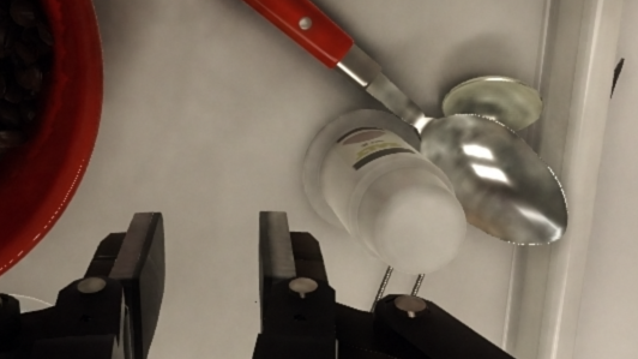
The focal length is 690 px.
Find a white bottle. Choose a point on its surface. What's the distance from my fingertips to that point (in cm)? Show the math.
Where the fingertips would meet: pixel (209, 249), depth ≈ 17.3 cm
White bottle: pixel (375, 191), depth ≈ 21.8 cm
Forward = object depth - fingertip depth = 21.8 - 17.3 = 4.5 cm
Right of the fingertips ≈ 5.0 cm
Down from the fingertips ≈ -1.0 cm
Distance = √(forward² + right² + down²) = √(4.5² + 5.0² + (-1.0)²) = 6.8 cm
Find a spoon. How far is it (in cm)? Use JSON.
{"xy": [458, 145], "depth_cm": 27.6}
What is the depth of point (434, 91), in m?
0.28
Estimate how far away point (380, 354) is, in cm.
11.8
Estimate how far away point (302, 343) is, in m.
0.10
